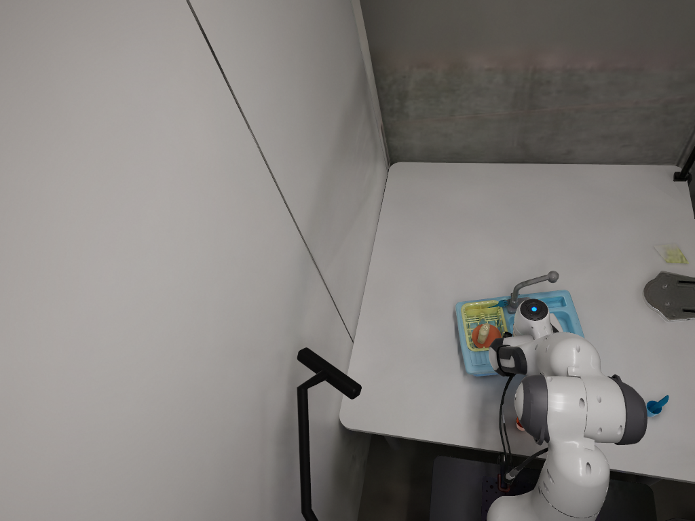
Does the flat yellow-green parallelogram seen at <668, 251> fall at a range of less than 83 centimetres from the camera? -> No
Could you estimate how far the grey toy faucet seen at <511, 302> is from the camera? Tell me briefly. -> Depth: 168 centimetres.
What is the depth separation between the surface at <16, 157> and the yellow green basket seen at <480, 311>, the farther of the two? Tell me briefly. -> About 124 centimetres further away.
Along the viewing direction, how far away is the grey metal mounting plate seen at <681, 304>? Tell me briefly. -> Around 169 centimetres.
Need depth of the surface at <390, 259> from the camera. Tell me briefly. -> About 205 centimetres from the camera.
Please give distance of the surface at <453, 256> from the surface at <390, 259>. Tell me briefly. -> Best guess: 25 centimetres.
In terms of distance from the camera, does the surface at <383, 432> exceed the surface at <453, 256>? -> No
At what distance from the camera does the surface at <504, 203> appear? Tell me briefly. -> 208 centimetres, roughly.
